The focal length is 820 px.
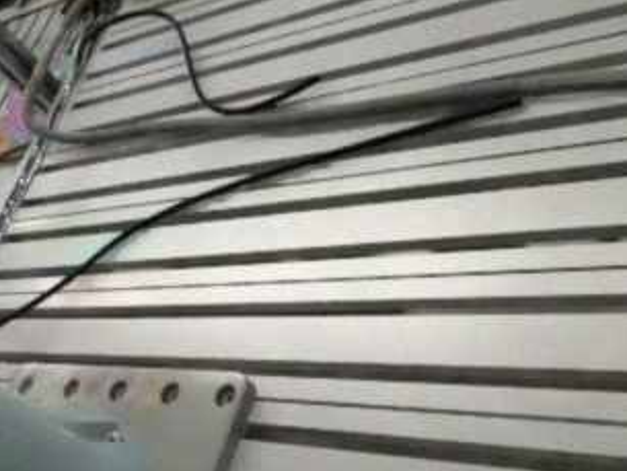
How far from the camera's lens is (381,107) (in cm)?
54.8

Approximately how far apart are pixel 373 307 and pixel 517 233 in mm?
89

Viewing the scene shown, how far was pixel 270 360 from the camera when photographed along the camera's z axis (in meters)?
0.481

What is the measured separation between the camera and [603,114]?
0.474 m

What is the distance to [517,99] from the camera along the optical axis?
49.7 centimetres

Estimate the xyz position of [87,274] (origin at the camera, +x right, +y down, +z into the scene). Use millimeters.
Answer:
(-183, 32, 644)

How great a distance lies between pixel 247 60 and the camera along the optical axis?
0.691m

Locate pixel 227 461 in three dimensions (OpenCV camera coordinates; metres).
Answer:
(-0.048, 0.126, 0.445)

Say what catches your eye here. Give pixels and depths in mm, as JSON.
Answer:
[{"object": "thin black cable", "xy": [346, 149], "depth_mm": 547}, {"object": "thick grey cable", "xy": [480, 91], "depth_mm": 510}]

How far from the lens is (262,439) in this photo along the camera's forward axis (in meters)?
0.463

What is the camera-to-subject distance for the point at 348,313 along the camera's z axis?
48.6 cm

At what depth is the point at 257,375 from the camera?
49.3cm
